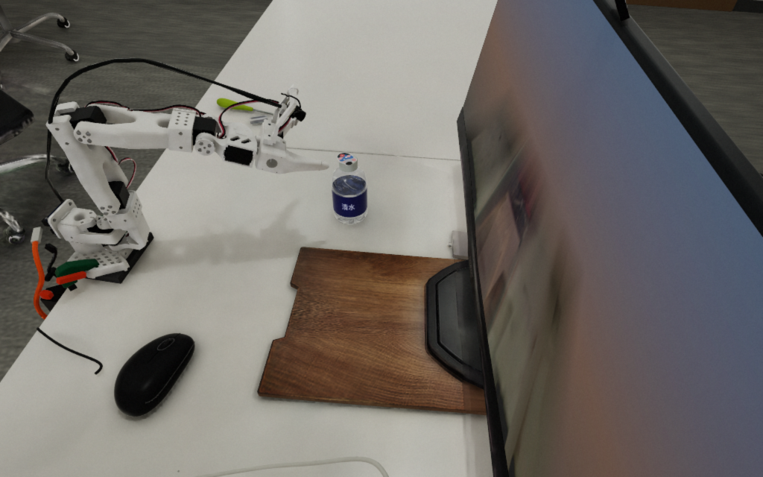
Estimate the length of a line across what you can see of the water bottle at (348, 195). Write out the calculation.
Actual size: about 5.7 cm
Endpoints: (332, 196), (367, 195)
Apparent size = sqrt((367 - 332)^2 + (196 - 195)^2) = 35 px
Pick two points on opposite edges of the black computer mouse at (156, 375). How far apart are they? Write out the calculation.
Actual size: about 6.6 cm
Endpoints: (131, 356), (172, 387)
Apparent size = sqrt((172 - 131)^2 + (387 - 356)^2) = 51 px
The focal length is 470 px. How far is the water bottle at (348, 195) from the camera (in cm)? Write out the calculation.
Distance from the camera = focal length * actual size / apparent size = 470 * 5.7 / 35 = 76.5 cm
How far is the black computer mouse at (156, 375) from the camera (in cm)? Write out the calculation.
Distance from the camera = focal length * actual size / apparent size = 470 * 6.6 / 51 = 60.8 cm
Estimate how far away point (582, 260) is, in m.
0.34
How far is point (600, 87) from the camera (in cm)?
35.3
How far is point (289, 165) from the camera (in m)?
0.64
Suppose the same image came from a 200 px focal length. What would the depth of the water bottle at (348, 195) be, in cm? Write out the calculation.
Distance from the camera = focal length * actual size / apparent size = 200 * 5.7 / 35 = 32.6 cm
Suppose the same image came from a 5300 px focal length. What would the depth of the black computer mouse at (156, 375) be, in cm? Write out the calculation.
Distance from the camera = focal length * actual size / apparent size = 5300 * 6.6 / 51 = 685.9 cm
